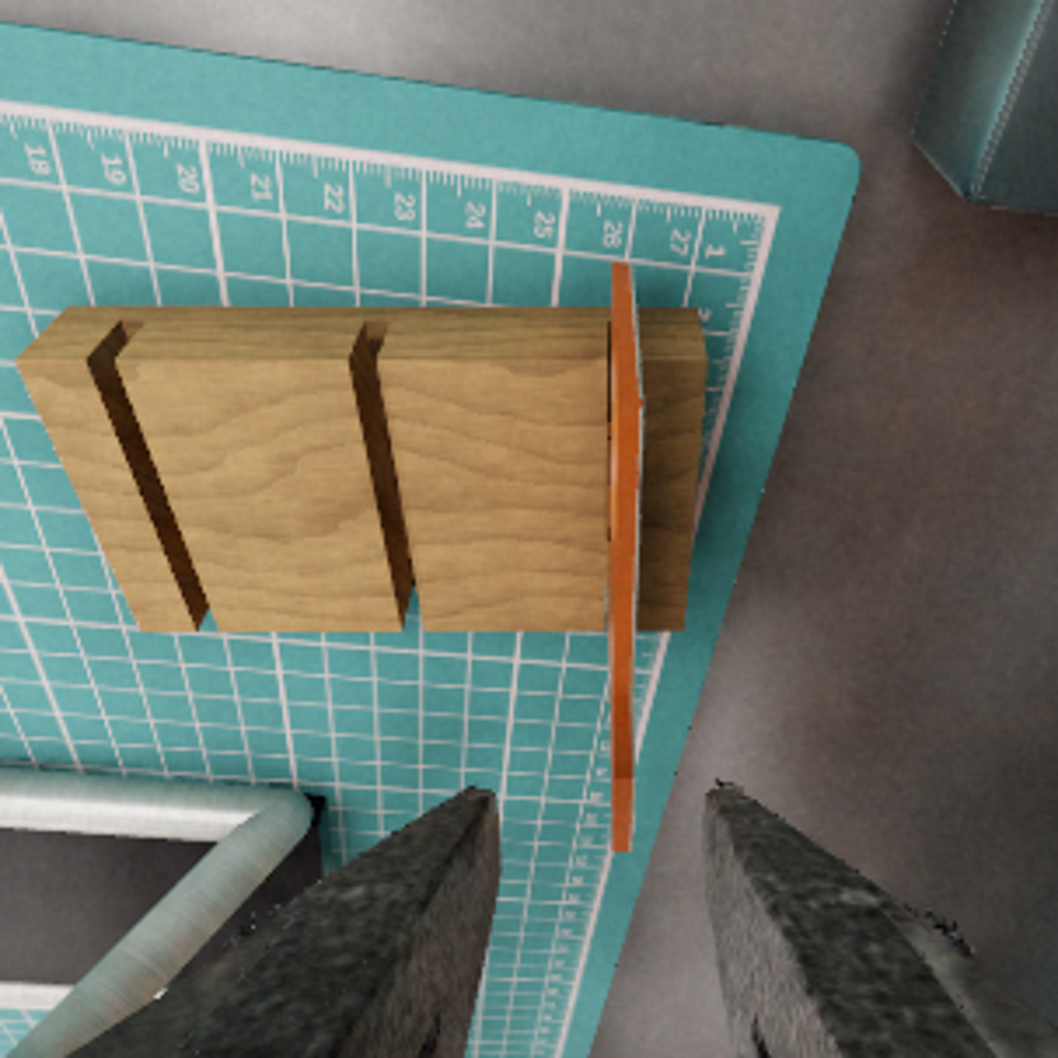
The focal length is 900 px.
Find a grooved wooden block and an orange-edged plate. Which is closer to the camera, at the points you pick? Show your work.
Grooved wooden block: pixel (263, 410), depth ≈ 12.9 cm
Orange-edged plate: pixel (626, 532), depth ≈ 10.8 cm
Comparison: 10.8 < 12.9
Closer to the camera: orange-edged plate
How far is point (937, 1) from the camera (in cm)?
11.5
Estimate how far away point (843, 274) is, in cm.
13.8
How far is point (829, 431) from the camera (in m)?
0.16
